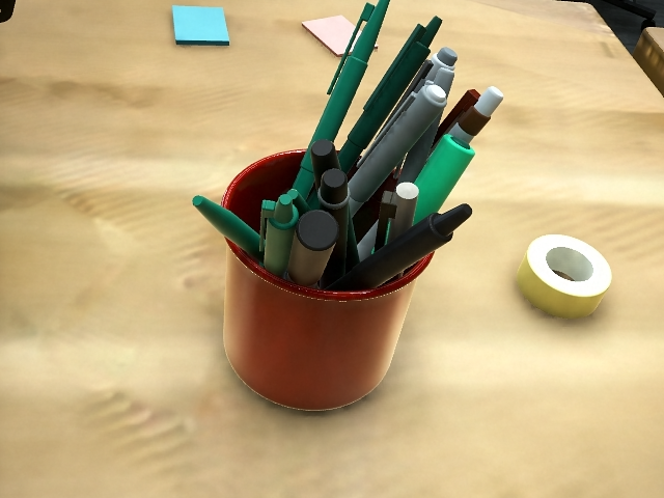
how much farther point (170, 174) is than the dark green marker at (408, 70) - 12 centimetres
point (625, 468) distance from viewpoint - 31 centimetres
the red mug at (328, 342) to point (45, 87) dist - 29 centimetres
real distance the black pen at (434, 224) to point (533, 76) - 37 centimetres
